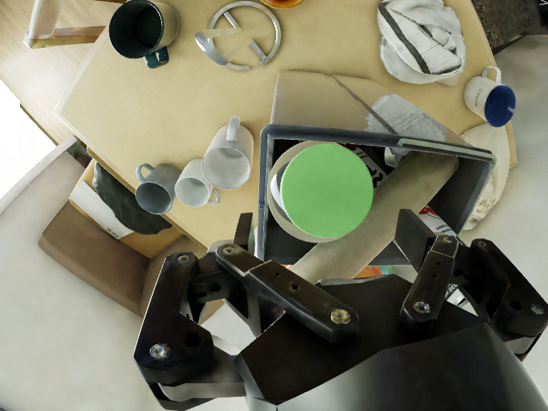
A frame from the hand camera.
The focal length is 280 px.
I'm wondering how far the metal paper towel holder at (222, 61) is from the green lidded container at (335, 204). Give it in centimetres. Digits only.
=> 15.0
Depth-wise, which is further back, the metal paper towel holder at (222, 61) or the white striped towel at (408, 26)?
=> white striped towel
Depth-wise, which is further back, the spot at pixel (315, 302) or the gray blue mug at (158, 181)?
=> gray blue mug at (158, 181)
